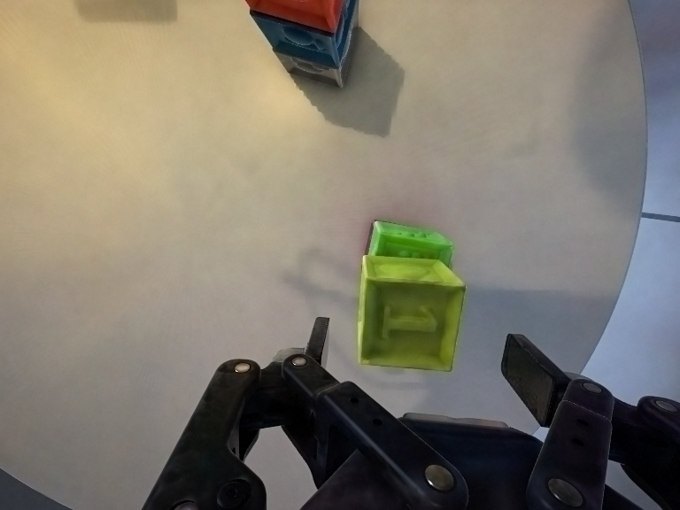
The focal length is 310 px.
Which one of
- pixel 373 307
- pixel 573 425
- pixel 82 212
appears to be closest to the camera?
pixel 573 425

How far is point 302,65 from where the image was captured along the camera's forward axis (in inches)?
10.39

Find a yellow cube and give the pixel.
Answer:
(407, 297)

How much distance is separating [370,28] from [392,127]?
0.087 m

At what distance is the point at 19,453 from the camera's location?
426mm

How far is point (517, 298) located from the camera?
332mm

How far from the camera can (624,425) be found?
0.098 metres

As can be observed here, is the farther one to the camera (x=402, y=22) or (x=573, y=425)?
(x=402, y=22)

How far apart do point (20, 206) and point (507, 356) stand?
482mm

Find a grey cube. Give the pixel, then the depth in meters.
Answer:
[337,76], 0.260 meters

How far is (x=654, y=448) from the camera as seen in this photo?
0.096 meters

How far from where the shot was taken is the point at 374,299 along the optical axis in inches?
6.82

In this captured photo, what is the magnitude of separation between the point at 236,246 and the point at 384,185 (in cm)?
17.0

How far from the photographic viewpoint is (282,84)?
0.971ft

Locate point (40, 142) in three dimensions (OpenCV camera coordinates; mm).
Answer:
(-311, -117, 322)

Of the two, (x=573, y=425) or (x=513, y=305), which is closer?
(x=573, y=425)

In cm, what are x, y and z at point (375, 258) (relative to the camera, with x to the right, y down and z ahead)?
(2.5, 0.3, 21.5)

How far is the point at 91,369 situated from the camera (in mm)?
386

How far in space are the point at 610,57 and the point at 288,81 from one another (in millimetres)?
289
